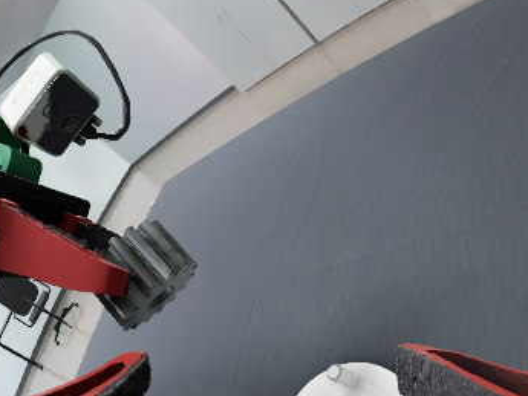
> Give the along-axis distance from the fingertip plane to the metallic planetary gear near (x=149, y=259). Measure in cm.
Roughly 3.7 cm.
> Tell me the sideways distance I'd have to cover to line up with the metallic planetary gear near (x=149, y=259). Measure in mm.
Left: 46 mm.
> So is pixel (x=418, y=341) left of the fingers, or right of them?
Right.
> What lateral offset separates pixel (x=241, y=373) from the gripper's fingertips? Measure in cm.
Left: 4.0 cm.
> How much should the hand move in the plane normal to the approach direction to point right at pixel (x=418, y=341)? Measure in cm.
Right: 12.1 cm; down: 6.6 cm.
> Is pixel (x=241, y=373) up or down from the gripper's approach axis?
Down.
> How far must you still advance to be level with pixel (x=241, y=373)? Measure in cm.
Roughly 30.3 cm.
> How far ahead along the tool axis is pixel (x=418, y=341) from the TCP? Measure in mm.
Roughly 187 mm.
